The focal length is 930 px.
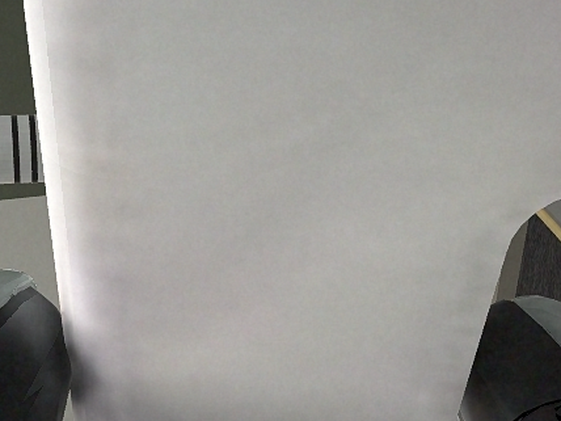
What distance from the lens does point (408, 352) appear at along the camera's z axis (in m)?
0.12

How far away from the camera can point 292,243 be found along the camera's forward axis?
10.6 centimetres

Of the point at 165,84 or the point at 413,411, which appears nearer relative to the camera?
the point at 165,84

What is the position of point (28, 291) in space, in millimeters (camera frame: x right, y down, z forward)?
(-34, 11, 123)

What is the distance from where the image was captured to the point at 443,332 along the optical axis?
11.7cm

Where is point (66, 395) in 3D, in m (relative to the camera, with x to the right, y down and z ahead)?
(-0.028, 0.024, 0.121)

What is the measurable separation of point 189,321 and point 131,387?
1.4 cm

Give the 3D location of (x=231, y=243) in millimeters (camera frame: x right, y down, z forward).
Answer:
(-6, 4, 105)

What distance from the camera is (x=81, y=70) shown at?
90 mm

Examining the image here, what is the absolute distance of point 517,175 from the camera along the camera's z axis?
0.10 meters

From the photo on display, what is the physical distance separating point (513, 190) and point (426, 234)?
0.034 feet

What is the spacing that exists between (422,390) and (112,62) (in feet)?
0.20

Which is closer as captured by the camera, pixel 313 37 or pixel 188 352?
pixel 313 37

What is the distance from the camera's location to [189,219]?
102mm

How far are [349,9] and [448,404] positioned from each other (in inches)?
2.38

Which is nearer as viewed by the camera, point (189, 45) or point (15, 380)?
point (189, 45)

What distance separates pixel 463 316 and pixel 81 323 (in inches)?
1.84

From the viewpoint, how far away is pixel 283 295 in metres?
0.11

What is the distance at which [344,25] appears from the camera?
8.8cm

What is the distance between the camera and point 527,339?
4.91 inches
